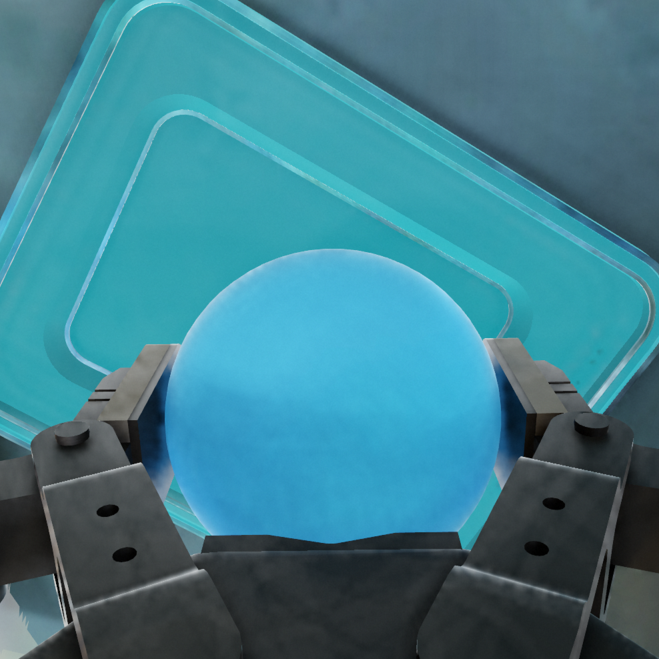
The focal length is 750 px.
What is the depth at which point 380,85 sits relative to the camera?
168mm

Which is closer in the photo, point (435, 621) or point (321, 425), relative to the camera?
point (435, 621)

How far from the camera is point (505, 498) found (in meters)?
0.09

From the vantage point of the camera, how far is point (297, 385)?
114 millimetres

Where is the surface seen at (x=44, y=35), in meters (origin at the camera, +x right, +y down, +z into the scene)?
(-0.063, -0.065, 0.165)

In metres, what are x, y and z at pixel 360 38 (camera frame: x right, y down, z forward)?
(0.007, -0.064, 0.165)

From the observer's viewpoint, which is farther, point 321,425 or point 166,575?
point 321,425

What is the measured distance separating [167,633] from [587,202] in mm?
147

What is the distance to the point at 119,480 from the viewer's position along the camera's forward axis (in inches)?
3.60

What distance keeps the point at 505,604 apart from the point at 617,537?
0.05 meters

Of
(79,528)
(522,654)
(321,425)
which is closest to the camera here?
(522,654)

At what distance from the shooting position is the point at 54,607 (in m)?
0.21

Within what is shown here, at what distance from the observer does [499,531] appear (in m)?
0.08

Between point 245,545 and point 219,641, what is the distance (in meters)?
0.03

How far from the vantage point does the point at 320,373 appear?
0.11m

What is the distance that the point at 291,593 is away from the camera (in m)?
0.08

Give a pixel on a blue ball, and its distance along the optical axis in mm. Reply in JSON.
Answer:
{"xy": [283, 396], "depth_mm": 114}
